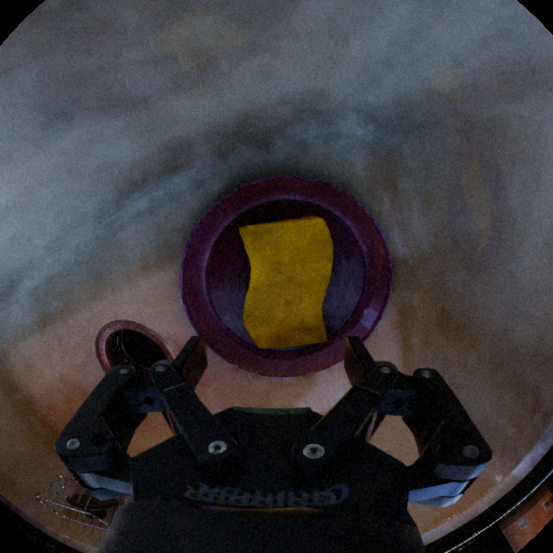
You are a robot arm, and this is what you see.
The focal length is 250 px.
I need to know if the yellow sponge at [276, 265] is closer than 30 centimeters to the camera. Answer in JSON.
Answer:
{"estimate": true}
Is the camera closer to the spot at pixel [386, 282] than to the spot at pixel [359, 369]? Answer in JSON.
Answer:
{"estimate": false}
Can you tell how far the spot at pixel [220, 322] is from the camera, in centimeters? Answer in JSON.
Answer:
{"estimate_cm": 23.6}
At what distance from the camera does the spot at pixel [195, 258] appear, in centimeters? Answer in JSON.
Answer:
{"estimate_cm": 20.8}
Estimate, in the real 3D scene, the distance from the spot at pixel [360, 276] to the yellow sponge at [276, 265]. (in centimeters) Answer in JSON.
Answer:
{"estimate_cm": 8.4}
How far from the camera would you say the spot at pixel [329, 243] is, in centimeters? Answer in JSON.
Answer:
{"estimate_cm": 20.3}
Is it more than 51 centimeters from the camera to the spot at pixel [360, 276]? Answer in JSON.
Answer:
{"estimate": false}
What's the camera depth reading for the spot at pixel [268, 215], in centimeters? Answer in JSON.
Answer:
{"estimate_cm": 20.7}
